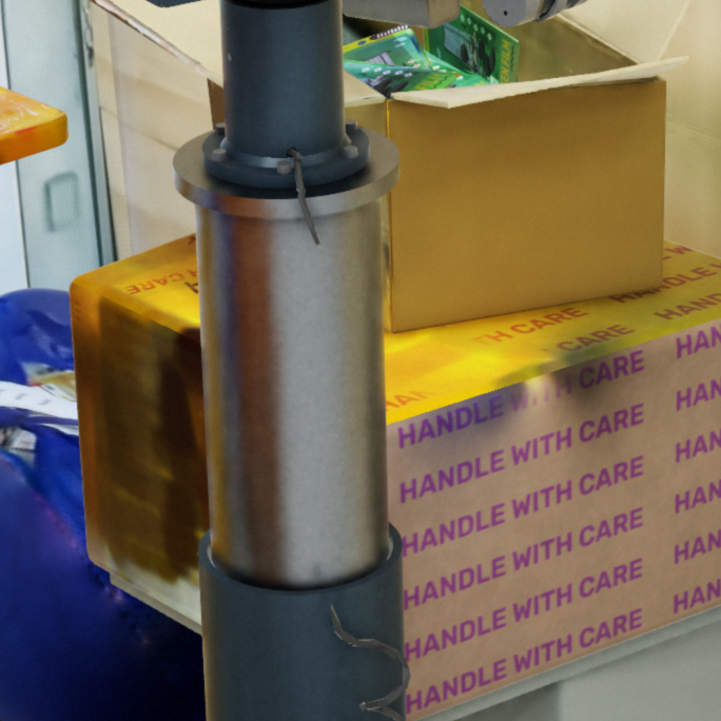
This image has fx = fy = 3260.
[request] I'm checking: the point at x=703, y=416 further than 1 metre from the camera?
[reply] Yep.
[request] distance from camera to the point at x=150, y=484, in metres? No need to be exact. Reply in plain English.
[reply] From the lens, the point at x=150, y=484 is about 2.9 metres away.
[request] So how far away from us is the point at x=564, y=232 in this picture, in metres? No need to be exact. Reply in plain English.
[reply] From the lens, the point at x=564, y=232 is about 2.8 metres away.
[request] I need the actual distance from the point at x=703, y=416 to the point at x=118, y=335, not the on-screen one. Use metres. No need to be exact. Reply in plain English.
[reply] From the point at x=703, y=416 to the point at x=118, y=335 it is 0.5 metres.
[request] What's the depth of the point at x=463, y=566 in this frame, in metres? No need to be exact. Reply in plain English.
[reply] The camera sees the point at x=463, y=566 at a depth of 2.7 metres.
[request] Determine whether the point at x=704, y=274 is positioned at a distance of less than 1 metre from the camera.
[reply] Nope.
